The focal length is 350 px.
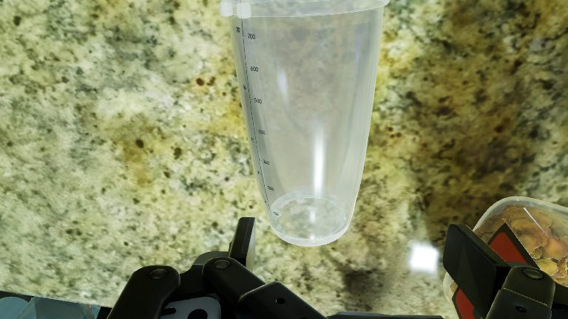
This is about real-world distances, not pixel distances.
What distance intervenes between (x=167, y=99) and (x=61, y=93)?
0.099 meters

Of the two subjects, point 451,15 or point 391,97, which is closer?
point 451,15

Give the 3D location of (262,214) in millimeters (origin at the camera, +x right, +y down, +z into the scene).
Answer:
(-21, 54, 341)

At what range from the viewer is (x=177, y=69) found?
28.8 centimetres

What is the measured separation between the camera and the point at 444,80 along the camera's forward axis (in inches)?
10.43

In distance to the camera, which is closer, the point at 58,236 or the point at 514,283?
the point at 514,283

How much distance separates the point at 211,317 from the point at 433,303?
0.327 metres

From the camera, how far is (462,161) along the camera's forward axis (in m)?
0.291

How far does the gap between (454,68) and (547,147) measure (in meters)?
0.103

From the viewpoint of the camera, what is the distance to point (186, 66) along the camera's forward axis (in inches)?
11.25

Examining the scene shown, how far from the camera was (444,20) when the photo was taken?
24.7 cm

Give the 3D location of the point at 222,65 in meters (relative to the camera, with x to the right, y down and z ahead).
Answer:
(-0.050, -0.077, 0.282)

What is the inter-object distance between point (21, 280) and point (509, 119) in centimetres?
55.6

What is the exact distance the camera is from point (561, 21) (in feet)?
0.783

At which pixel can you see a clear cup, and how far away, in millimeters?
[309,51], 178 millimeters

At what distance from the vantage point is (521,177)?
290 millimetres

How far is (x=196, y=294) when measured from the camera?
105 millimetres

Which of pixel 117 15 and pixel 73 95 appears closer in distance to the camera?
pixel 117 15
